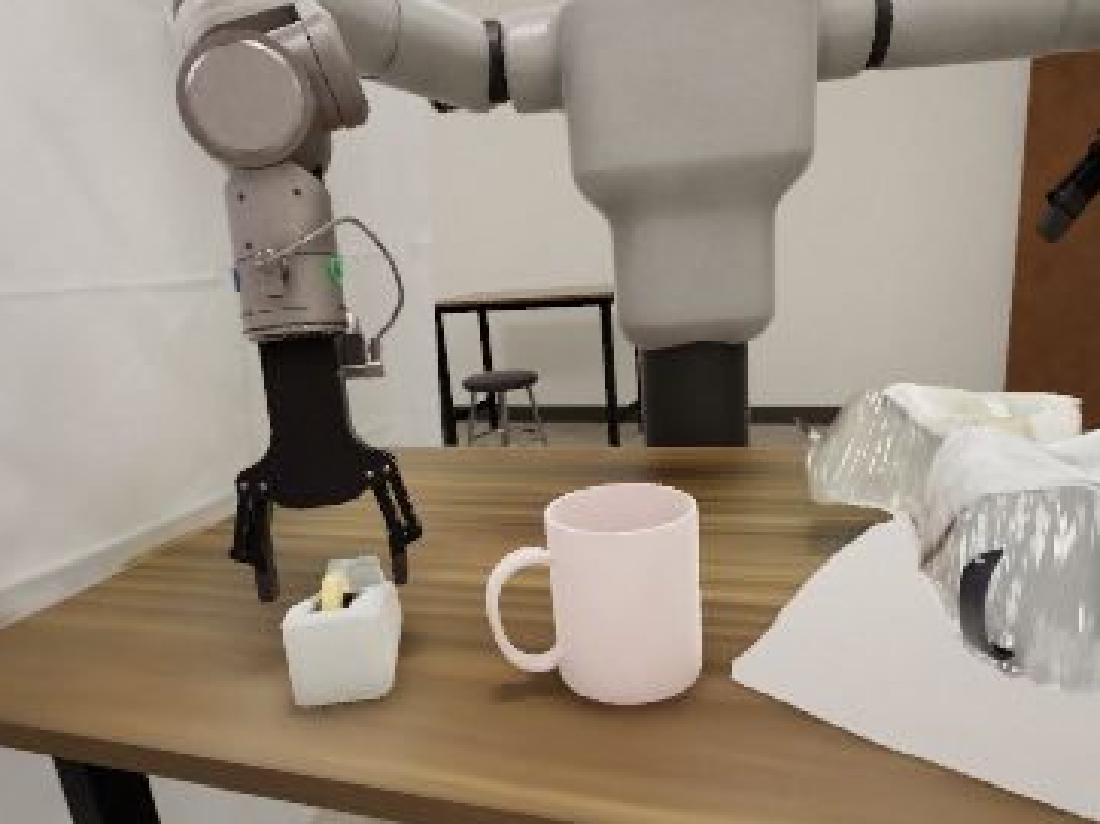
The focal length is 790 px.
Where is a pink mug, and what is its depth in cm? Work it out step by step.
Pixel: (618, 621)
Opposite edges: (486, 598), (698, 592)
Apparent span = sqrt((698 - 486)^2 + (598 - 592)^2) = 212 px
Actual span: about 11.0 cm
Depth = focal length * actual span / apparent span = 790 * 11.0 / 212 = 41.0 cm
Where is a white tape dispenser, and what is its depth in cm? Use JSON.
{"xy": [338, 670], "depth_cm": 43.1}
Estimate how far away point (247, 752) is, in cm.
40.4
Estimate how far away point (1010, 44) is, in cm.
80.8
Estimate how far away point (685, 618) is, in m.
0.410
